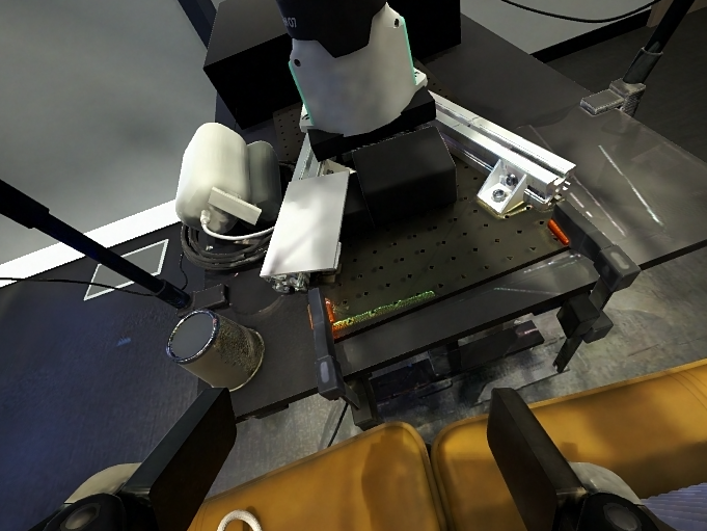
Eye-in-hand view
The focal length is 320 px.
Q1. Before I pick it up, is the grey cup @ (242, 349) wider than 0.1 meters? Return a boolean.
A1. false

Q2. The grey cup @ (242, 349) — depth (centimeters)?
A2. 31.6 centimeters

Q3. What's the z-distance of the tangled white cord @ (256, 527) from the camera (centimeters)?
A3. 27.0 centimeters

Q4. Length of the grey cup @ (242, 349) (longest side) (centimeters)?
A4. 9.0 centimeters

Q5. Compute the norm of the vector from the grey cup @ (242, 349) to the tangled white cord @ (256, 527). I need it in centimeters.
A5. 15.3 centimeters

